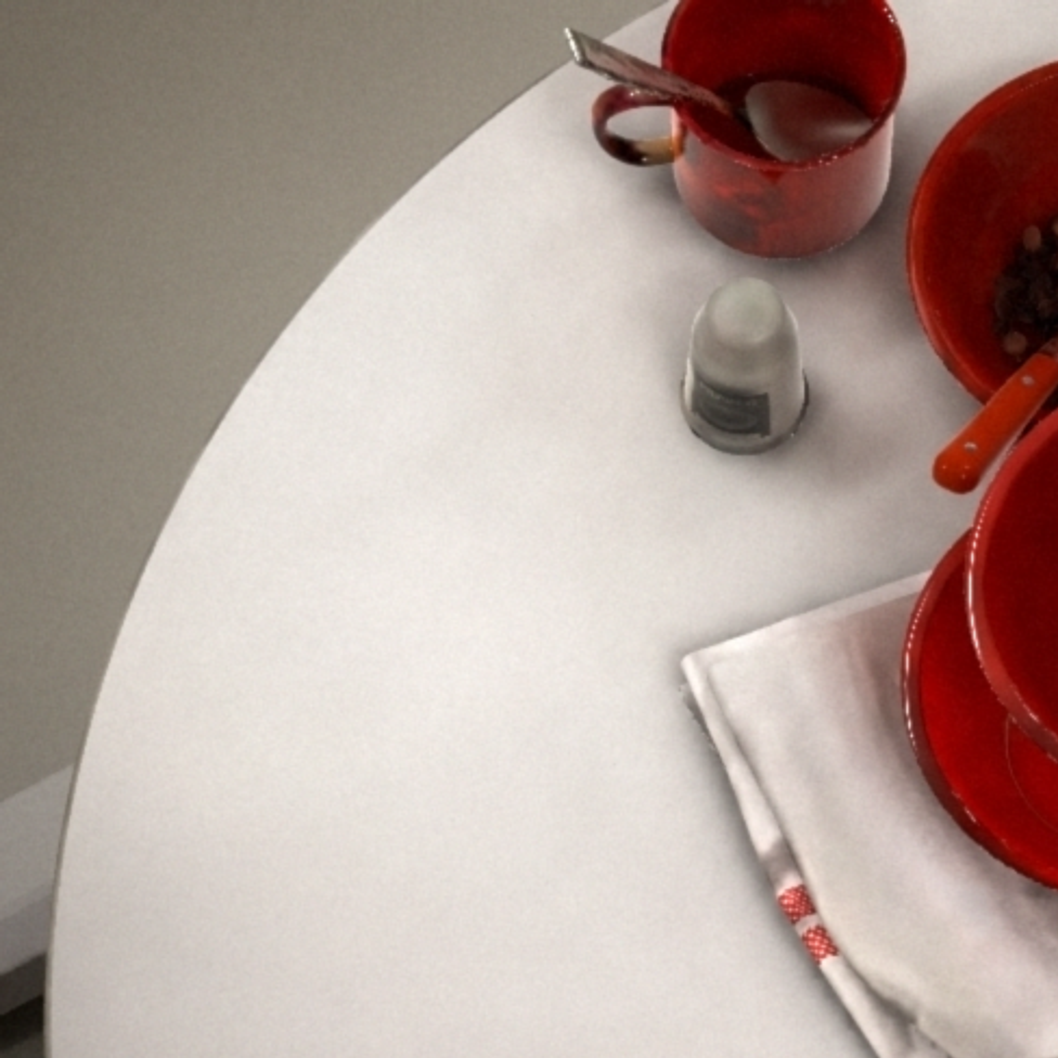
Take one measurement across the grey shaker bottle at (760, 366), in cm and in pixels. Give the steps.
Real size ≈ 4.0 cm
Endpoints: (687, 366), (801, 366)
Size in the image = 801 - 687 = 114 px
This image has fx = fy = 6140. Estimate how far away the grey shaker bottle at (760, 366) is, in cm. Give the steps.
Distance = focal length · real size / size in the image = 6140 · 4.0 / 114 = 215.4 cm
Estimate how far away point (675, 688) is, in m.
2.160
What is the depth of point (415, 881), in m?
2.129
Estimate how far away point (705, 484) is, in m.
2.192
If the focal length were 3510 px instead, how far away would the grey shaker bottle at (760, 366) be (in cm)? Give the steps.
Distance = focal length · real size / size in the image = 3510 · 4.0 / 114 = 123.2 cm
